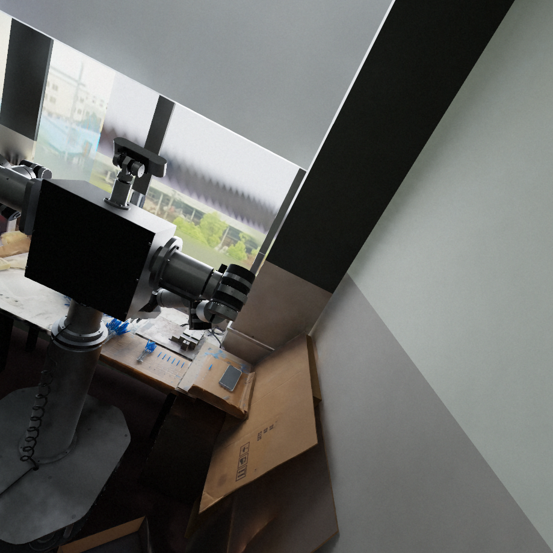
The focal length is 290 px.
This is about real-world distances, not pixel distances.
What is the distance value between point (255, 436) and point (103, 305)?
2.364ft

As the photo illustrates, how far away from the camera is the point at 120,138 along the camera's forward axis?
2.656ft

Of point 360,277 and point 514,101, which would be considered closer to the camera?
point 514,101

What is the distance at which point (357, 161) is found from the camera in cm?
138.1

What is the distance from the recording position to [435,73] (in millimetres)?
1278

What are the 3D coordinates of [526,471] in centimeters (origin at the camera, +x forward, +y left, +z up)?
(41.1, -34.6, -27.5)

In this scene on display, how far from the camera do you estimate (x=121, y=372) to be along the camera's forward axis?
199.5 centimetres

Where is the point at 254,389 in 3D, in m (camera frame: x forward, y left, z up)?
(1.375, 0.120, -0.560)

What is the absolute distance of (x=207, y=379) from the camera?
1.310m

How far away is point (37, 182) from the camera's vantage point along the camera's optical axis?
2.404 ft

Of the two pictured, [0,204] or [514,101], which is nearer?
[514,101]

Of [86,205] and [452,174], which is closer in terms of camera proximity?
[86,205]

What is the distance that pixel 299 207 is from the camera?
4.757 ft

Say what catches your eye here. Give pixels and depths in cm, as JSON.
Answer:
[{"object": "brown board", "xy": [125, 348], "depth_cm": 123.7}, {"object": "brown cardboard box", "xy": [272, 395], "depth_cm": 121.2}]

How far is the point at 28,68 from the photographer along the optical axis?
154.6 cm

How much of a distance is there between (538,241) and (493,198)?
0.718 ft

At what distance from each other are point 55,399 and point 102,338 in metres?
0.268

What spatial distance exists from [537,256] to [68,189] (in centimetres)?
106.7
